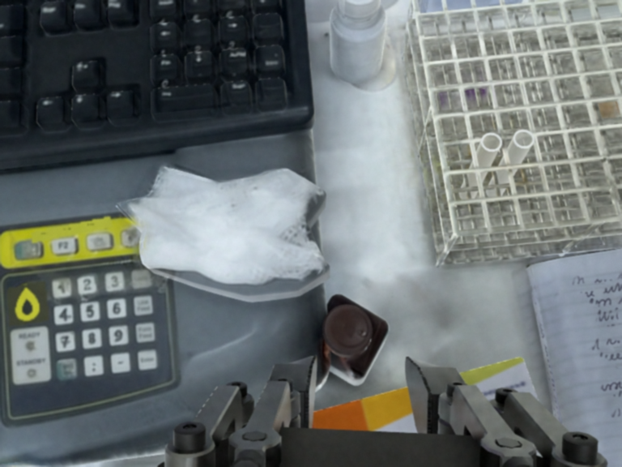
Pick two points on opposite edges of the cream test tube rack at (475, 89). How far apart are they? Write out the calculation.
True size ≈ 17.7 cm
Edge pixels: (511, 4), (511, 258)
Size in pixels = 258 - 4 = 254 px
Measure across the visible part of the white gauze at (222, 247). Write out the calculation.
True size ≈ 6.0 cm
Edge pixels: (222, 294), (223, 180)
Size in pixels = √((223 - 222)² + (294 - 180)²) = 114 px
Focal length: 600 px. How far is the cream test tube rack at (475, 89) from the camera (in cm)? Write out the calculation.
Distance from the camera = focal length × true size / size in pixels = 600 × 17.7 / 254 = 41.8 cm
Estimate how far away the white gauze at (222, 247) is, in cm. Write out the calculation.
Distance from the camera = focal length × true size / size in pixels = 600 × 6.0 / 114 = 31.6 cm
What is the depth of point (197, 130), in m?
0.319
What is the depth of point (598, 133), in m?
0.349
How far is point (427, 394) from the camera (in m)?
0.175
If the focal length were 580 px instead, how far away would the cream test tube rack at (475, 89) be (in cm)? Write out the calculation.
Distance from the camera = focal length × true size / size in pixels = 580 × 17.7 / 254 = 40.4 cm
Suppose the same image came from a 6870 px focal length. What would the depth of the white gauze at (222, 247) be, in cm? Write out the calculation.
Distance from the camera = focal length × true size / size in pixels = 6870 × 6.0 / 114 = 361.6 cm
